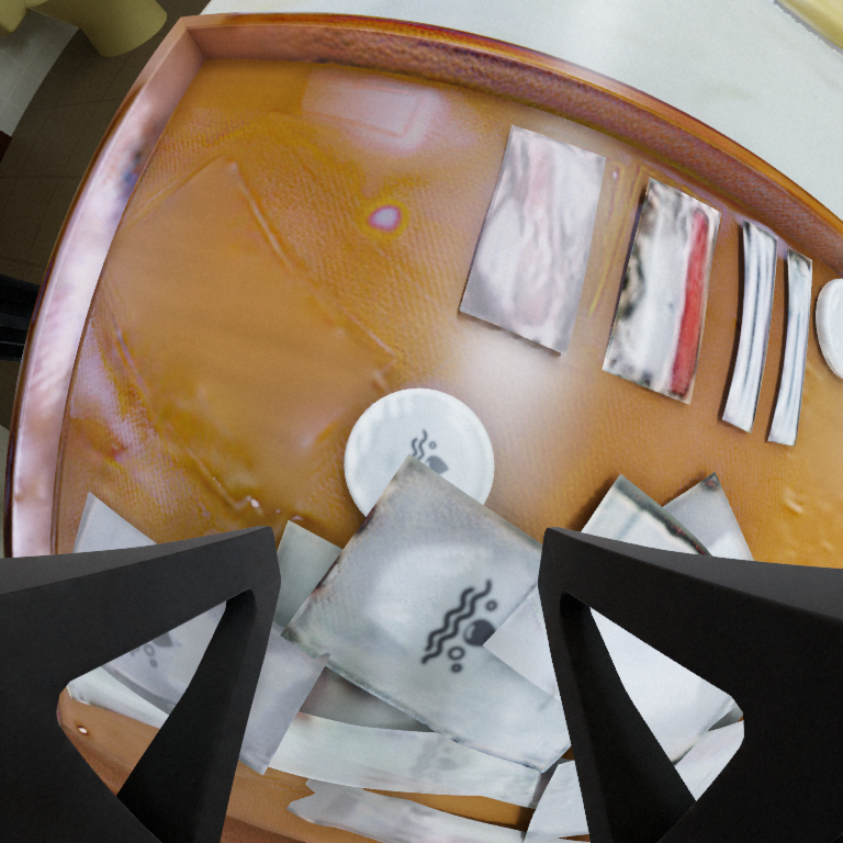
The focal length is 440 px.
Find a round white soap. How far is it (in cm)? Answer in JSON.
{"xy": [372, 460], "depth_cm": 12.2}
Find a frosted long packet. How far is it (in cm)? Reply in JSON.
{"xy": [298, 752], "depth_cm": 12.4}
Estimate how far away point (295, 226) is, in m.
0.128
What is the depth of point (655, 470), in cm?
13.0
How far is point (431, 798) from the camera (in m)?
0.136
